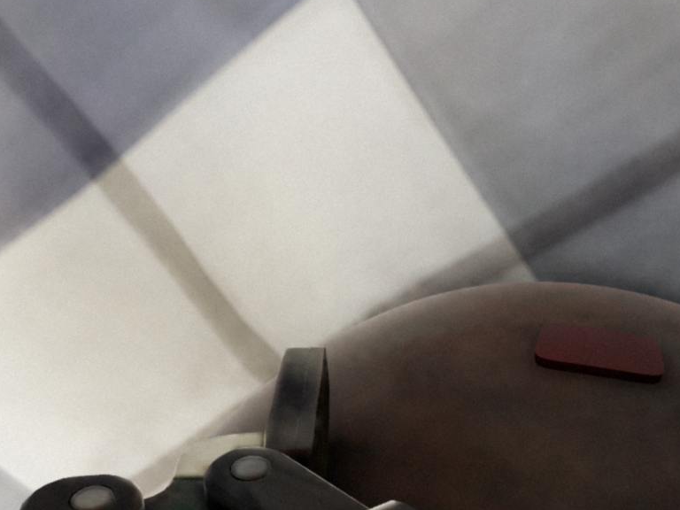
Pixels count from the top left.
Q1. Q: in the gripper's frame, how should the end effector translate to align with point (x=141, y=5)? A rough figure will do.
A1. left: 4 inches and up: 2 inches

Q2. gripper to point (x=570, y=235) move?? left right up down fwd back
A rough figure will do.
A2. right: 0 inches, up: 0 inches and forward: 2 inches

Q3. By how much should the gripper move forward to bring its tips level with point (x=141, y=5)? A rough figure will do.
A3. 3 inches

